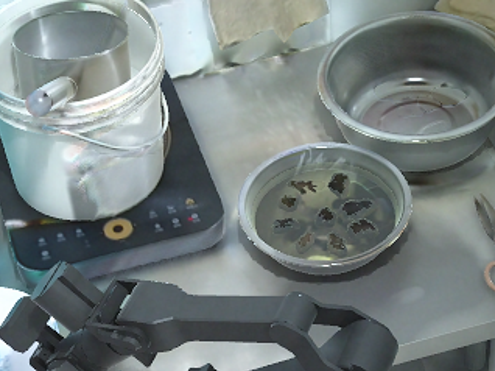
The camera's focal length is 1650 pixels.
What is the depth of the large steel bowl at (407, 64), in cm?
238.8
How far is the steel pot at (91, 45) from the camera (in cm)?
216.1
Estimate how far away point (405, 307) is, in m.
2.139
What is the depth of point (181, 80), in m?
2.481
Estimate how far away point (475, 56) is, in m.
2.355
